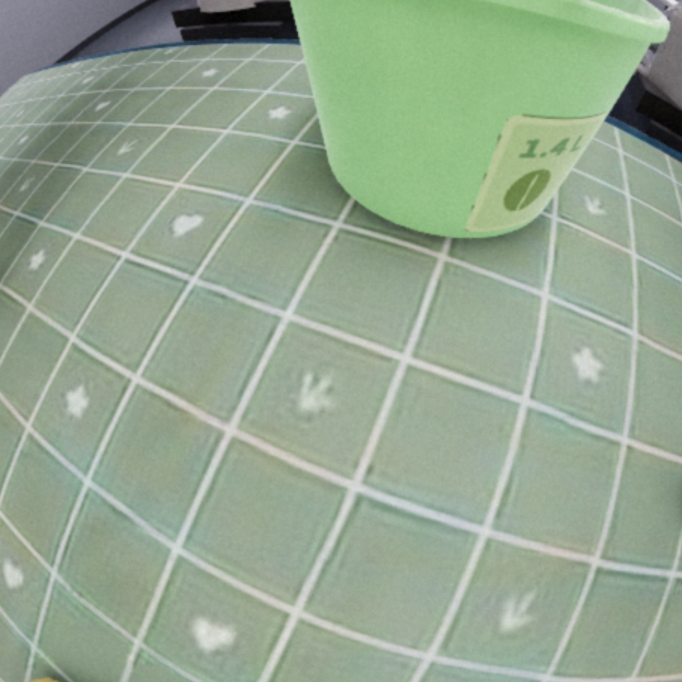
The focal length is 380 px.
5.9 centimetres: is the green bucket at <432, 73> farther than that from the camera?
Yes
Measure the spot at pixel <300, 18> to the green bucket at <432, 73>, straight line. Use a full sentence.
The distance of the spot at pixel <300, 18> from the green bucket at <432, 73> is about 5.3 centimetres.
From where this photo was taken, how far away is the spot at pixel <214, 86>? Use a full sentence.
The estimated depth of the spot at pixel <214, 86> from the camera is 22.5 centimetres.
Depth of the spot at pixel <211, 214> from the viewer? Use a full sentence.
The distance from the camera to the spot at pixel <211, 214> comes out to 16.9 centimetres.
